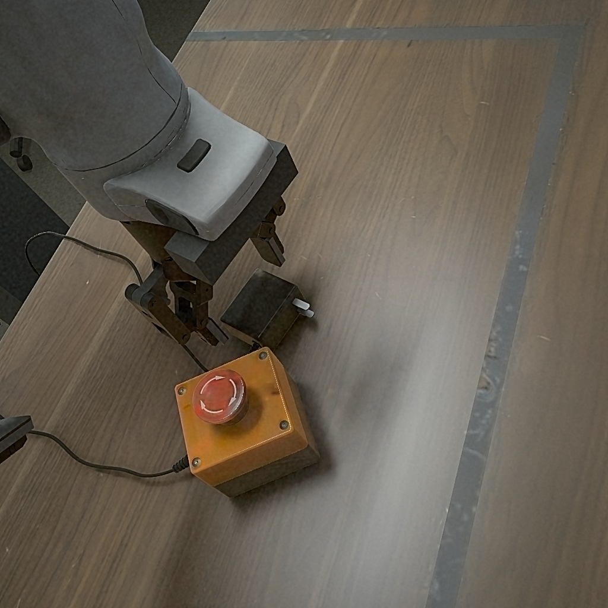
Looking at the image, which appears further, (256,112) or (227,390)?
(256,112)

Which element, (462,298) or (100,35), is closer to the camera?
(100,35)

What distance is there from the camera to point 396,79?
652 mm

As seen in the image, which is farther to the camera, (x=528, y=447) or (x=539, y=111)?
(x=539, y=111)

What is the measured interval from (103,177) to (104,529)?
0.949 ft

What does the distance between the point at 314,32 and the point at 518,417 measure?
1.674 ft

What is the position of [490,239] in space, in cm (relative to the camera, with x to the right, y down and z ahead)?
(15.3, -5.3, 52.1)

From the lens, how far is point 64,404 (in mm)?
566

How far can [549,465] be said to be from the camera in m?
0.418

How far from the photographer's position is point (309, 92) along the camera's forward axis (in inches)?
26.90

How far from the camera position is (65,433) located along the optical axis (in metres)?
0.550

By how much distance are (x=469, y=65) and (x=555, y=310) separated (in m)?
0.290

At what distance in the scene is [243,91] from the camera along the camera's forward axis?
28.29 inches

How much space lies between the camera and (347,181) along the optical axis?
60.0 centimetres

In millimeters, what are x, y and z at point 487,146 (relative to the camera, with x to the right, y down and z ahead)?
(166, -142, 571)

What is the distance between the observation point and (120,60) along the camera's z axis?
0.303 metres

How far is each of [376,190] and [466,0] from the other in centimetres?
26.5
